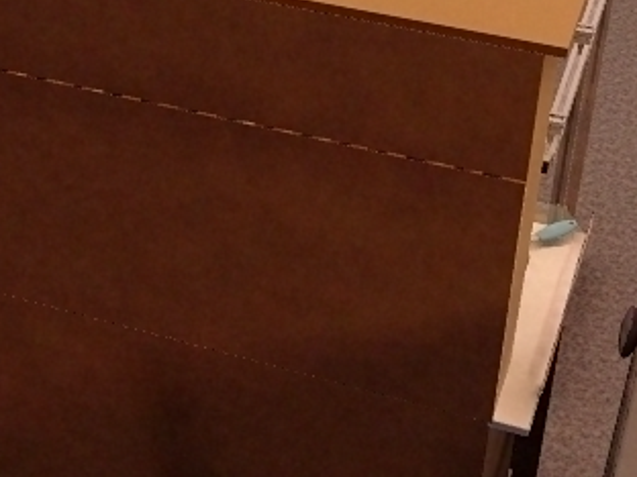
the depth at the surface at (629, 180)? No need to be exact. Tell me briefly. I'd say 2.5 m.
From where this photo was taken, how far away is the surface at (397, 90)? No need to be exact. Tell me briefly. 1.0 m, roughly.
Say which is more distant from the camera: the surface at (19, 392) or the surface at (574, 333). Tell me briefly. the surface at (574, 333)
From where the camera sits, does the surface at (613, 241) lie nearer than the surface at (339, 302)? Return a boolean. False
